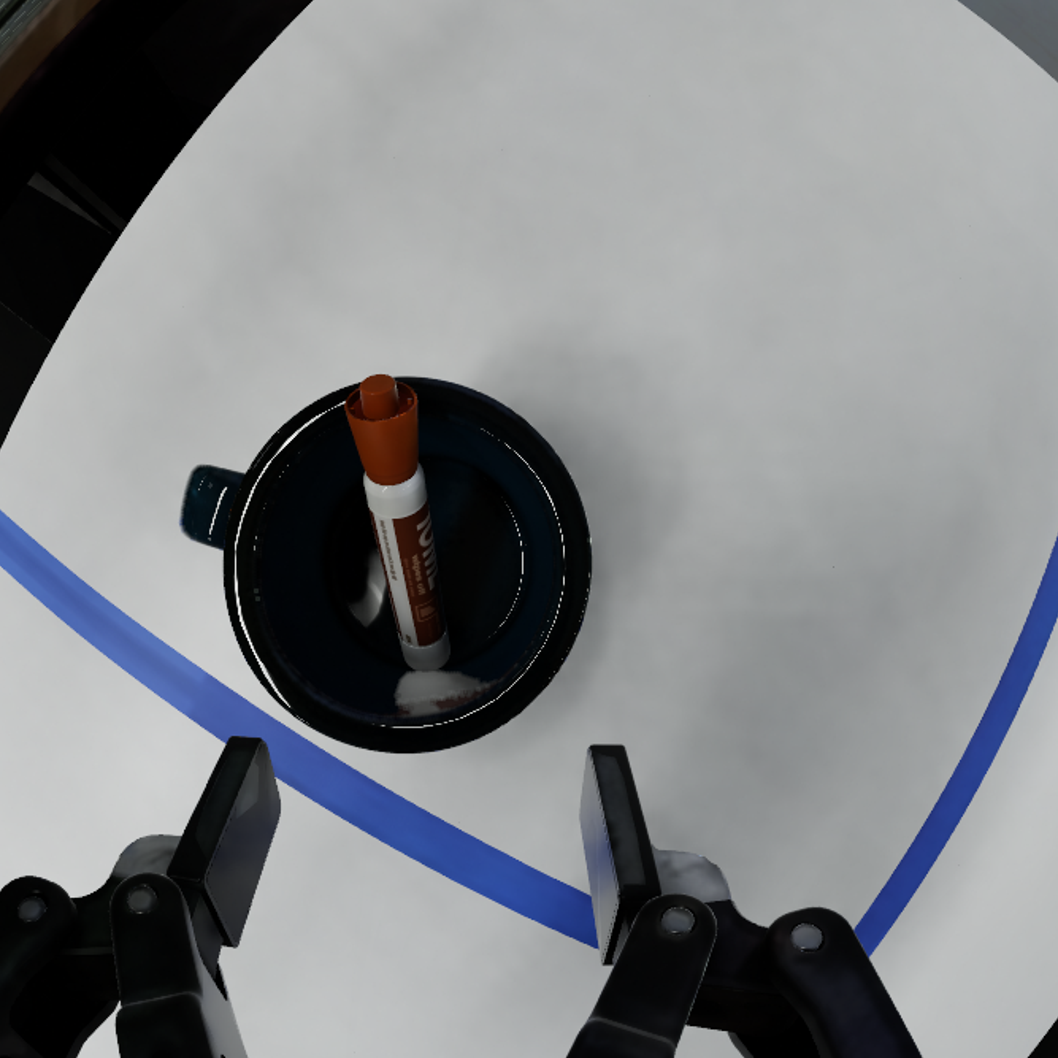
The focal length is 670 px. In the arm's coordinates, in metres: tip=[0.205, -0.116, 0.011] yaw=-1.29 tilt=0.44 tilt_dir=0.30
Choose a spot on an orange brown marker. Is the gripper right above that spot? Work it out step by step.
Orange brown marker: pixel (422, 627)
Going straight down, the gripper lands at: (445, 702)
Gap right in the image ≈ -0.010 m
Gap up in the image ≈ 0.017 m
Image right, in the arm's axes = (cos(yaw), sin(yaw)) = (cos(-1.29), sin(-1.29)) = (0.277, -0.961)
Image up, in the arm's axes = (-sin(yaw), cos(yaw)) = (0.961, 0.277)
Move = gap right × image right + gap up × image up = -0.010 × (0.277, -0.961) + 0.017 × (0.961, 0.277) = (0.014, 0.014) m
New position = tip + move = (0.205, -0.116) + (0.014, 0.014) = (0.219, -0.102) m
Length of the move = √(0.014² + 0.014²) = 0.01980 m
Lined up (within 0.02 m)? 0.01980 < 0.02, so yes
